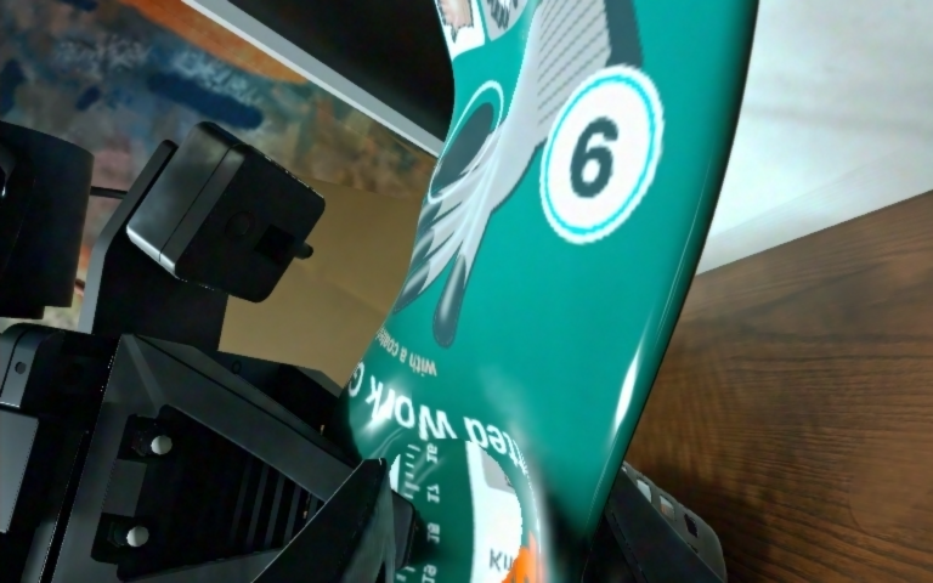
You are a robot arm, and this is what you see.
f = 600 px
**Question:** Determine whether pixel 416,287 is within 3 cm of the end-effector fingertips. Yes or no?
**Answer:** no

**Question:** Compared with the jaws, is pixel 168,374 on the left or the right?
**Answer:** left

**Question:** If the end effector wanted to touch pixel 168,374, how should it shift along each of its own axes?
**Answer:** left: 7.4 cm / down: 1.0 cm / forward: 4.6 cm

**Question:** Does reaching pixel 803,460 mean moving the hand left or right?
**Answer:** right

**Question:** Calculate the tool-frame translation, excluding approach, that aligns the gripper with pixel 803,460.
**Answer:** right: 24.2 cm / down: 24.2 cm

